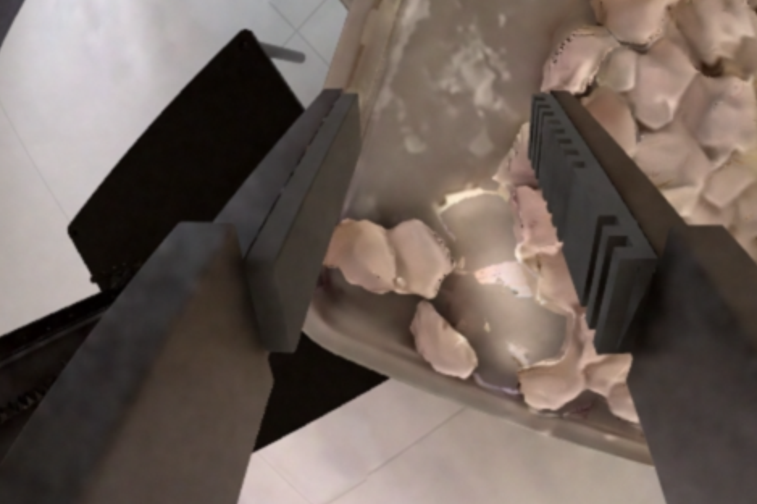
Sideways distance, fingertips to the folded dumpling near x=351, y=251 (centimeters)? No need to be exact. With respect to the gripper tips, the lateral displacement of the folded dumpling near x=351, y=251 is 4 cm to the left.
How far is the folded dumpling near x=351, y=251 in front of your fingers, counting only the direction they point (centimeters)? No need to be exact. Looking down the gripper's axis, the fingertips are behind the folded dumpling near x=351, y=251 by 8 cm.
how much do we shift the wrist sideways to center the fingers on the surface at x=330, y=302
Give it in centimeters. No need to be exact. Measured sideways from the fingers, the position of the surface at x=330, y=302 is 5 cm to the left.
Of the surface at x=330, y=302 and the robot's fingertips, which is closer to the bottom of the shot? The surface at x=330, y=302 is nearer the bottom of the shot than the robot's fingertips.
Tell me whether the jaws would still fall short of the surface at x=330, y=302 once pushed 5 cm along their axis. yes
